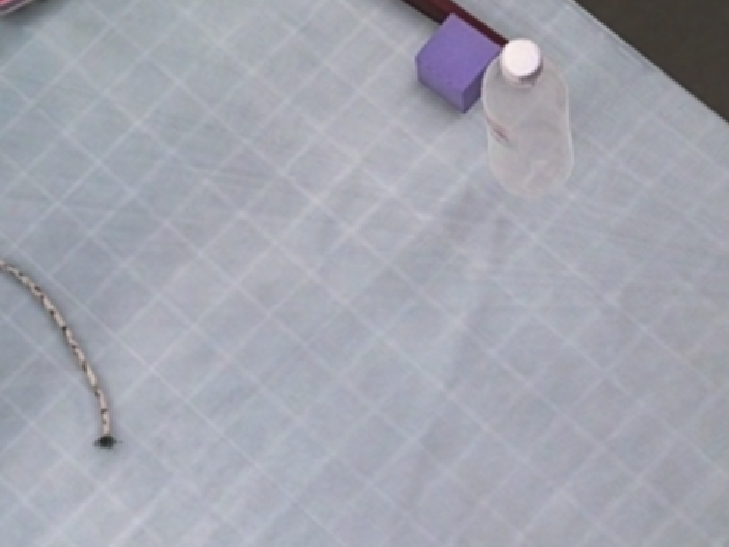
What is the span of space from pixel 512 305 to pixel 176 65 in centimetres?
34.9

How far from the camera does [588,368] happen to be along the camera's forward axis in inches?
82.57

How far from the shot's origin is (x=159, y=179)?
2.168 m

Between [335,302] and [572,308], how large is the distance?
0.191 meters

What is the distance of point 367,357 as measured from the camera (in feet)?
6.924

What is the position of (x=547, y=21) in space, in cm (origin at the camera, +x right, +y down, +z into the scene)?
(15.3, -21.1, 219.4)

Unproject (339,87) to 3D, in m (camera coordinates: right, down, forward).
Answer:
(-0.021, -0.154, 2.185)

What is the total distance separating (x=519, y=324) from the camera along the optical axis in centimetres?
211.2

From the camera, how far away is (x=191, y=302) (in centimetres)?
213.3

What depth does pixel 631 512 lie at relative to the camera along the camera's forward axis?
2.059m

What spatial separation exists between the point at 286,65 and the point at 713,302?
0.406m

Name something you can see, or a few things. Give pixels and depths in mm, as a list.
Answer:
- purple cube (437, 62): 2134 mm
- clear water bottle (536, 113): 1977 mm

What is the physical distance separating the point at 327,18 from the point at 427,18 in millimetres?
83

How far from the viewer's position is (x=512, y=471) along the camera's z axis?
6.805 feet

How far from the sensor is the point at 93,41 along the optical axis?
2.210m
